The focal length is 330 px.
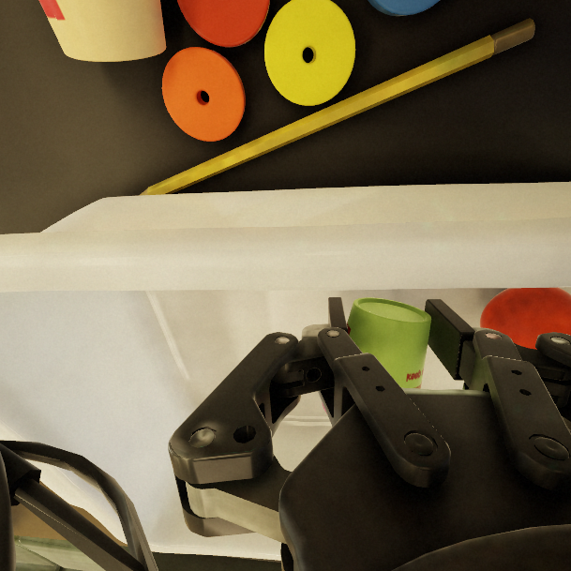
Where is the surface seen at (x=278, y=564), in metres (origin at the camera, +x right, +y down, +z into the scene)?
(-0.013, 0.578, 0.681)

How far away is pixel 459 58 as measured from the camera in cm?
12.5

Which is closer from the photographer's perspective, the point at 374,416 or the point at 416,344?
the point at 374,416

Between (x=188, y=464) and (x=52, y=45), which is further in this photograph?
(x=52, y=45)

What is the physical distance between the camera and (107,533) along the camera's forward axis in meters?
0.62

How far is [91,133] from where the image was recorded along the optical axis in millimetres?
163

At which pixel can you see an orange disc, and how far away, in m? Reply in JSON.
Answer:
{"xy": [225, 106], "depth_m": 0.140}

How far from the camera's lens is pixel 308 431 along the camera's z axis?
0.30 metres

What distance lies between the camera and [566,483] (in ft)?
0.20

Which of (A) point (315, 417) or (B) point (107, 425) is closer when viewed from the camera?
(B) point (107, 425)

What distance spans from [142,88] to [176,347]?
0.562ft

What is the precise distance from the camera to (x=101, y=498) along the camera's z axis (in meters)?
0.20

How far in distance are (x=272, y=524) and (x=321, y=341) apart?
0.06 meters

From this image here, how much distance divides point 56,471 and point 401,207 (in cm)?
20.9

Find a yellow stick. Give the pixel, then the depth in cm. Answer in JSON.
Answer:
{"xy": [320, 123], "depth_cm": 14.4}

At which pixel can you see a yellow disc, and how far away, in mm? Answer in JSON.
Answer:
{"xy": [317, 13], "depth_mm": 118}

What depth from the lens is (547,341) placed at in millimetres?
110

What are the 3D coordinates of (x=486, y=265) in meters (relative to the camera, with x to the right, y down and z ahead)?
(0.046, -0.005, 0.074)

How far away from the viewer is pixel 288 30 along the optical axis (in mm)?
122

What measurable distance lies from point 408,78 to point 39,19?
0.15m
